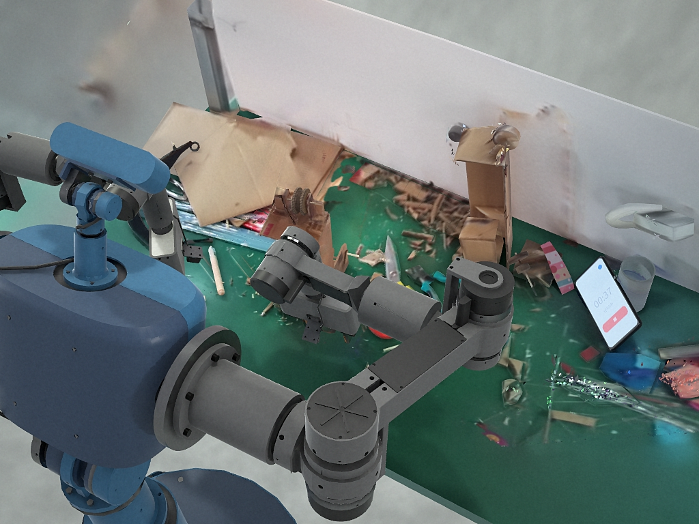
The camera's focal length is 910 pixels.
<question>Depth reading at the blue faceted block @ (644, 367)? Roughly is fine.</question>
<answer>5 feet</answer>
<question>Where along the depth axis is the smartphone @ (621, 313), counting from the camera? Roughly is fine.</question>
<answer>5 feet</answer>
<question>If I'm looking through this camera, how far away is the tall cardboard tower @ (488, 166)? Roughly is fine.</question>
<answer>5 feet</answer>
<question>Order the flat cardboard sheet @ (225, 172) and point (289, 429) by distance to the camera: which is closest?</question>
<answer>point (289, 429)</answer>
